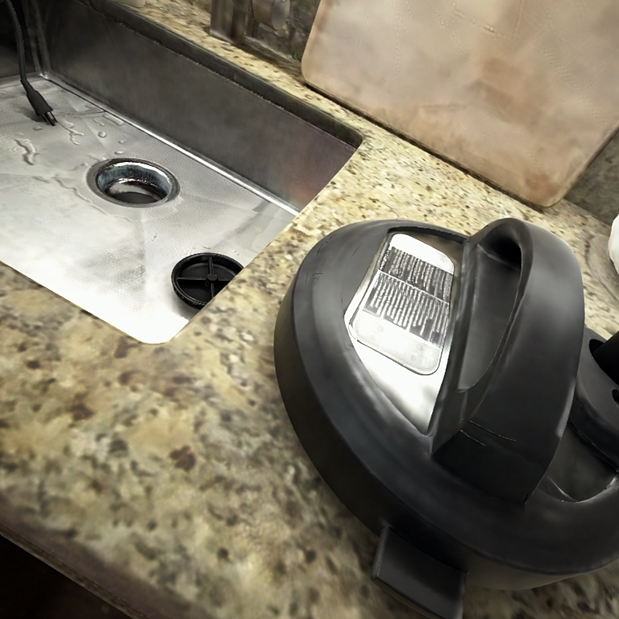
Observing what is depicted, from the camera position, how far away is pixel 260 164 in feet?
1.811

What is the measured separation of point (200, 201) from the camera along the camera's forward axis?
530 millimetres

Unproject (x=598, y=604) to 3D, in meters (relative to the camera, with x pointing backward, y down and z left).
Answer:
(-0.182, 0.143, -0.140)

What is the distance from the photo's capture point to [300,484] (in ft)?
0.571

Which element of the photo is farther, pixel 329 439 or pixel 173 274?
pixel 173 274

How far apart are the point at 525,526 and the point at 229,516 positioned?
0.119 metres

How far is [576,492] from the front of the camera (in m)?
0.165

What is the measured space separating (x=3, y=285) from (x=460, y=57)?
49.5 cm

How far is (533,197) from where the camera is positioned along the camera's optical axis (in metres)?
0.473

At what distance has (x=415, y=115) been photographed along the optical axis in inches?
18.73

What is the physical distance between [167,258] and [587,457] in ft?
1.385

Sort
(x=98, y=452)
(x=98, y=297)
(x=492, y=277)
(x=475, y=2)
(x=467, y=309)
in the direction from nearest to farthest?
(x=98, y=452), (x=467, y=309), (x=492, y=277), (x=98, y=297), (x=475, y=2)

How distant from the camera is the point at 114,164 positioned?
529 mm

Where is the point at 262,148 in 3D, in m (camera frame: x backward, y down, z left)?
(-0.536, -0.230, 0.067)

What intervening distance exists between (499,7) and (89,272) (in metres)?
0.521

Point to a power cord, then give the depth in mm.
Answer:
[35,98], 510 mm

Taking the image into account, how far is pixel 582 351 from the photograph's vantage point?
7.95 inches

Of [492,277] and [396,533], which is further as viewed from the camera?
[492,277]
